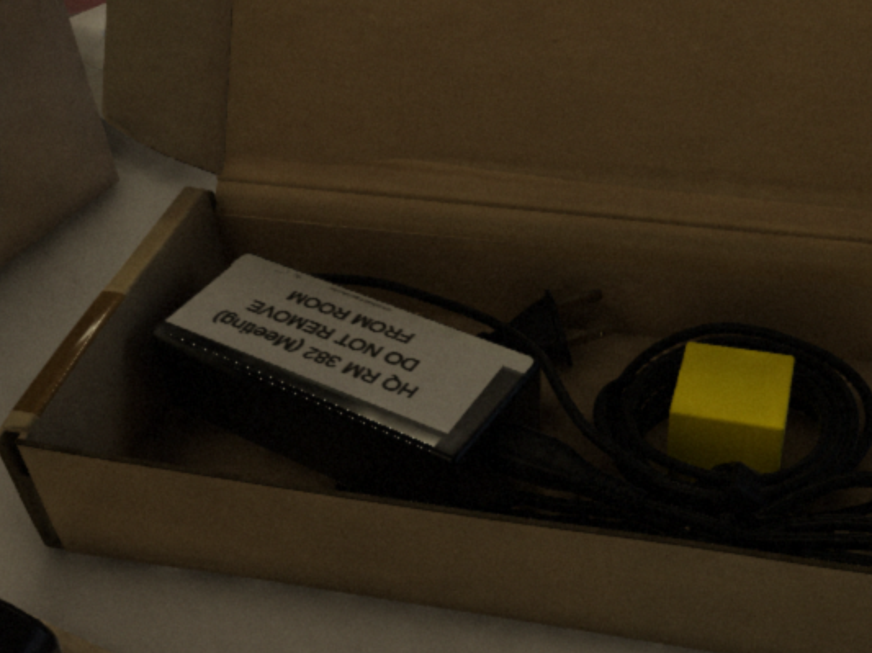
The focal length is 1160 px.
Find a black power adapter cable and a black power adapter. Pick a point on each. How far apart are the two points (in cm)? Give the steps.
Black power adapter cable: at (565, 401), depth ~ 31.4 cm
Black power adapter: at (241, 373), depth ~ 32.5 cm
Difference in the image plane ~ 9.0 cm
Depth difference = 32.5 - 31.4 = 1.1 cm
Straight-line distance = sqrt(difference in the image plane**2 + depth difference**2) = sqrt(9.0**2 + 1.1**2) = 9.1 cm
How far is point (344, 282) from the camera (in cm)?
37.5
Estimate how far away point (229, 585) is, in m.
0.315
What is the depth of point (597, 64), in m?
0.358
